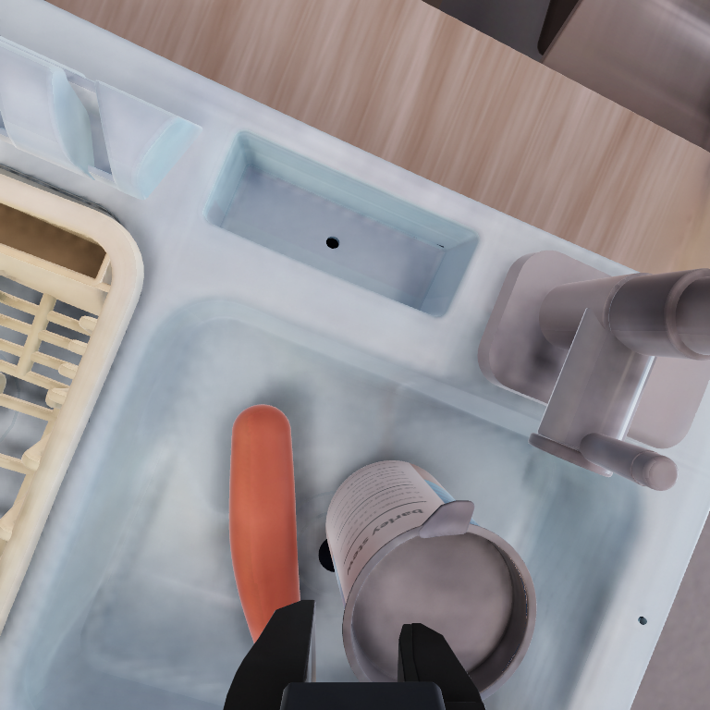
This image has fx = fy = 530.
Input: dist the grey faucet handle seen at column 618, row 454 to the orange-red carrot seen at column 270, row 450, in inches?
Output: 5.2
Input: dist the spot at column 482, row 216 to the spot at column 384, row 585, in inches?
Output: 5.3
Input: dist the yellow dish rack seen at column 78, row 268 to the spot at column 247, row 300, in inches?
Output: 2.9
Input: dist the spot at column 175, row 498 to the spot at column 627, row 268, in inches?
Output: 8.5
Input: dist the spot at column 46, row 274 to the spot at column 537, row 689, in inches?
Output: 10.1
Input: In this picture, how far from the camera is the grey faucet handle seen at column 618, row 454, in inches?
Output: 5.1
Input: How far is the yellow dish rack seen at column 78, row 268 from where the picture was taken, in inches?
Output: 8.2
